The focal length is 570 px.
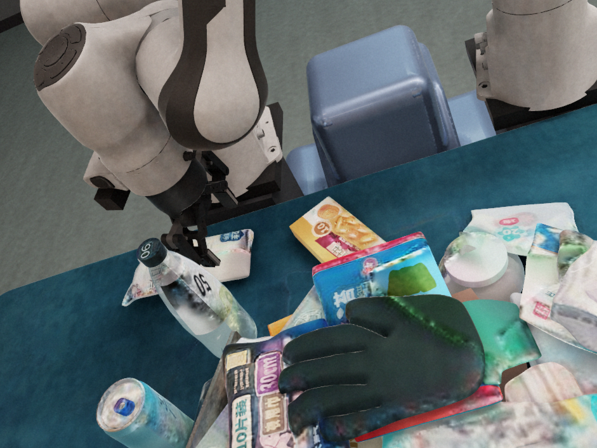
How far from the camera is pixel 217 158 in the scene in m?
0.744

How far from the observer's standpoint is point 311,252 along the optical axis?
78.0 centimetres

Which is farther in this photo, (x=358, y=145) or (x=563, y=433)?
(x=358, y=145)

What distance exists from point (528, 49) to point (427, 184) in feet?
0.699

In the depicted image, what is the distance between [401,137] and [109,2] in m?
0.511

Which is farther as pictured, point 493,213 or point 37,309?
point 37,309

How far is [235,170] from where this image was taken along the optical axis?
88.1 cm

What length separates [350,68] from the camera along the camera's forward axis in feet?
3.241

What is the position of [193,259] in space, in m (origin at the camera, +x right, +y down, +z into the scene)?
(-0.128, 0.044, 0.694)

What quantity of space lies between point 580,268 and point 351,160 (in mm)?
545

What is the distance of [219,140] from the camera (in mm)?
511

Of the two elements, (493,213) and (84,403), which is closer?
(493,213)

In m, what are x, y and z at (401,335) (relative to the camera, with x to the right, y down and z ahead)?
(0.096, 0.104, 0.533)

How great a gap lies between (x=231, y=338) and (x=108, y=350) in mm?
270

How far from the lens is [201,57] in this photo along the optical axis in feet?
1.529

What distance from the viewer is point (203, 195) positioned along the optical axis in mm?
715

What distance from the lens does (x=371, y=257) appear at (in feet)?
2.029
